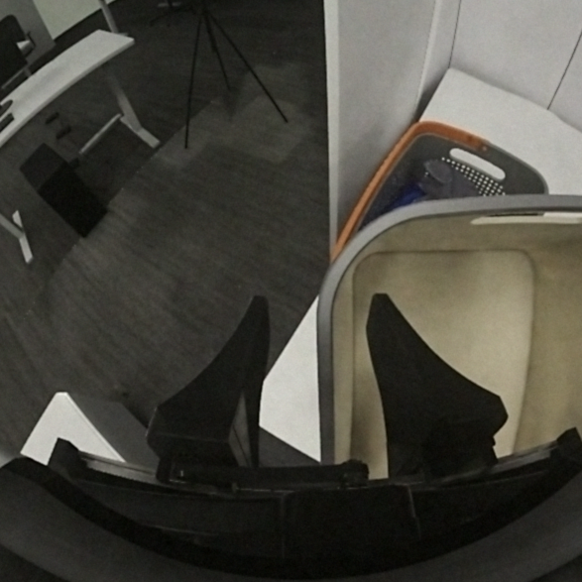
Find the depth of the computer seen at (40, 164). Give it in m. No need to be exact. 1.3
How far does pixel (182, 188) lie from the point of view of this shot (m)? No need to be exact. 1.7
How far does the camera sit from pixel (518, 115) (m)? No need to be exact. 0.7
Could you estimate how far pixel (460, 292) is from the camera (m)? No need to be exact. 0.3
Looking at this photo, is pixel (265, 170) or pixel (84, 392) farther from where the picture was taken? pixel (265, 170)
In this picture, how far from the camera is pixel (75, 184) (m)? No need to be exact. 1.4
need distance the computer seen at (40, 164) to pixel (84, 392)
Give it in m. No need to be exact. 1.2
